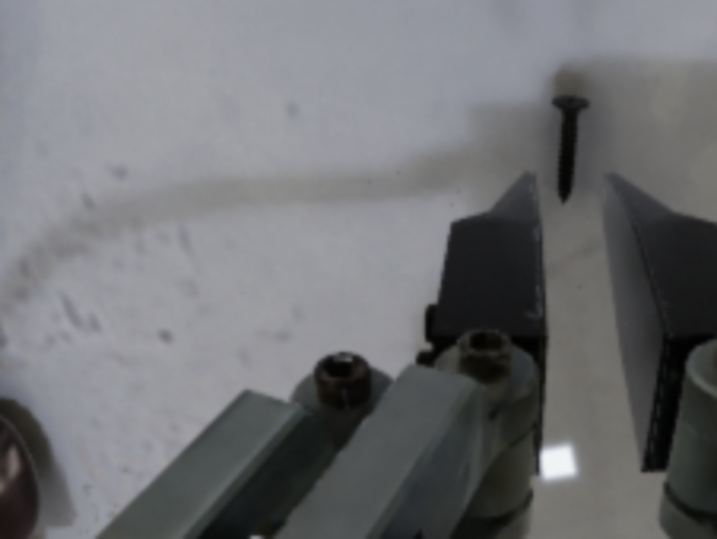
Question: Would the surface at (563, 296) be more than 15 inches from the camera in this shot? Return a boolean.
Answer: false

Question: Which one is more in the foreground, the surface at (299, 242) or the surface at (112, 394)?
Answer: the surface at (299, 242)

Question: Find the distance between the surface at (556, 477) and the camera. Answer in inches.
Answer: 7.6 inches

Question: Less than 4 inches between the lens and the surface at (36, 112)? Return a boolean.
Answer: false

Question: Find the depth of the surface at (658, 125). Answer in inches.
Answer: 6.1 inches

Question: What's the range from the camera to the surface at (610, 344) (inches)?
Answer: 6.9 inches

